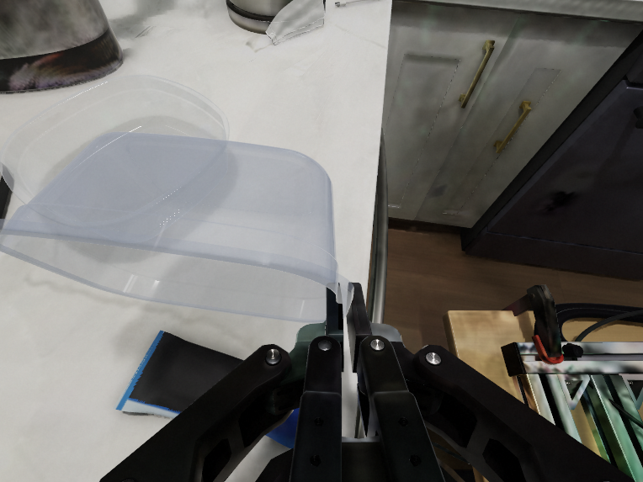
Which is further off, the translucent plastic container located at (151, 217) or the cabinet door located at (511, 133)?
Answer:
The cabinet door
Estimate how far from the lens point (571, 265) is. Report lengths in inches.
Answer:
47.5 inches
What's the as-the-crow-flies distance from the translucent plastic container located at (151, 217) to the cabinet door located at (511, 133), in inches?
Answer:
36.3 inches
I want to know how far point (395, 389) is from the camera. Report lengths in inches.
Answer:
3.5 inches
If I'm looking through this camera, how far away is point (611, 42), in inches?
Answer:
23.7 inches
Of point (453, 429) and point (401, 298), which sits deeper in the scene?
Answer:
Point (401, 298)
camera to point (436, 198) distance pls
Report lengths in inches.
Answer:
42.8 inches
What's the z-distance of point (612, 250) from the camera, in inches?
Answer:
42.6 inches
